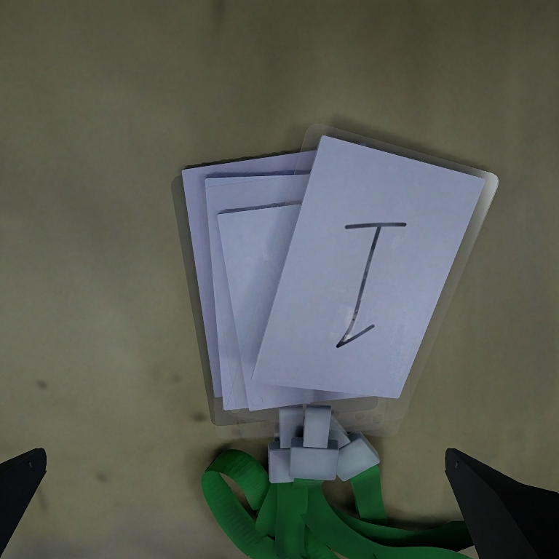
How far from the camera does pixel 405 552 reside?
0.29 m

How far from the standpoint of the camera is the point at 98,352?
0.24 meters

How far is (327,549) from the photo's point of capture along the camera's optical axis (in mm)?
294

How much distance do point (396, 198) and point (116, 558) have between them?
0.782 ft

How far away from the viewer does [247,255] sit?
21.4cm

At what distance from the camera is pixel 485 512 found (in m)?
0.12

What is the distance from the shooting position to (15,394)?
246mm

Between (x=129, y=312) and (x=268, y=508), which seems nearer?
(x=129, y=312)

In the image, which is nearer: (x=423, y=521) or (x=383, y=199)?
(x=383, y=199)

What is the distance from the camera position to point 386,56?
0.19m

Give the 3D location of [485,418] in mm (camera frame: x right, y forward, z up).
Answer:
(100, 272, -67)

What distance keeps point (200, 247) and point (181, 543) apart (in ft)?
0.56

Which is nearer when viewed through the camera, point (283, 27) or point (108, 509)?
point (283, 27)

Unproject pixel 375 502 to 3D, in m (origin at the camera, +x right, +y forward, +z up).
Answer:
(0.049, 0.288, -0.114)

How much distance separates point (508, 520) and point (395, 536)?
0.21 m

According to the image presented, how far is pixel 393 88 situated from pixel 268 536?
8.67 inches

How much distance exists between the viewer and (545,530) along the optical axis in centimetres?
10.0
